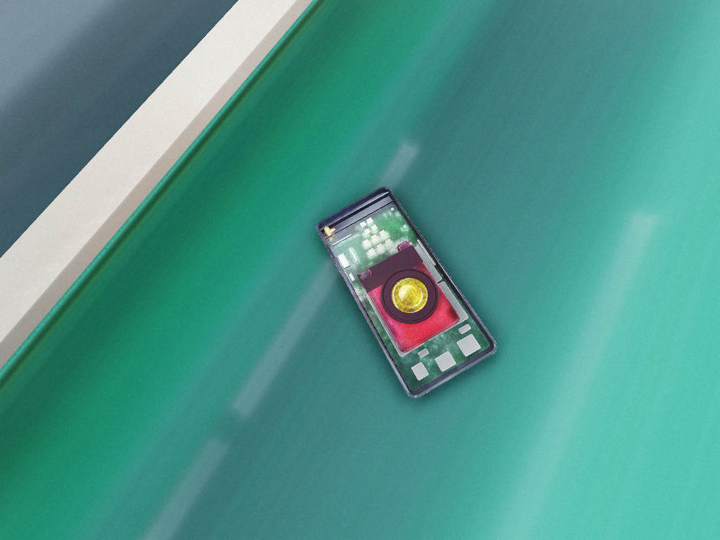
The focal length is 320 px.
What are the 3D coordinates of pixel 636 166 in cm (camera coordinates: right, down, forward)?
(15.9, -5.9, 18.1)

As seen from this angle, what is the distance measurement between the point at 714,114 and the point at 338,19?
0.263 m

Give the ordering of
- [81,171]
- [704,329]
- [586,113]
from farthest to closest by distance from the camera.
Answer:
[81,171]
[586,113]
[704,329]

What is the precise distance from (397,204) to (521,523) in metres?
0.163

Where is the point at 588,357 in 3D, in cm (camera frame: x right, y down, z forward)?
(11.1, 4.2, 15.3)

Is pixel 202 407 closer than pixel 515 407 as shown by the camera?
No

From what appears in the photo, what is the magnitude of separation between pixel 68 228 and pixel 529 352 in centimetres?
29.4

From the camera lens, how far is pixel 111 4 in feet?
0.977

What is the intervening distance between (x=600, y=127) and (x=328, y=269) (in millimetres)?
187

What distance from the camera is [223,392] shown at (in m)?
0.173

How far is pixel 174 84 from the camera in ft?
0.808

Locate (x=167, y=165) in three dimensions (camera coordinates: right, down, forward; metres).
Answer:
(-0.140, -0.076, 0.230)

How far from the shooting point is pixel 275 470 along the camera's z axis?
0.513 ft

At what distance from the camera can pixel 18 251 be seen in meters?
0.213

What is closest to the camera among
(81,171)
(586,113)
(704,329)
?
(704,329)

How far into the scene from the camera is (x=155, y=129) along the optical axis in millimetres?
233

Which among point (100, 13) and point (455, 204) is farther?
point (100, 13)

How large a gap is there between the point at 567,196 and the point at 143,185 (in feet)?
0.898

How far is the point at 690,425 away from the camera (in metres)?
0.139

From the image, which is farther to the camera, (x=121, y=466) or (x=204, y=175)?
(x=204, y=175)

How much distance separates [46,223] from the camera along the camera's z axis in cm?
21.8

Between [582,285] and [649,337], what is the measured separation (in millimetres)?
36

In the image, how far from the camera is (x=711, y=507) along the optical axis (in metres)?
0.129
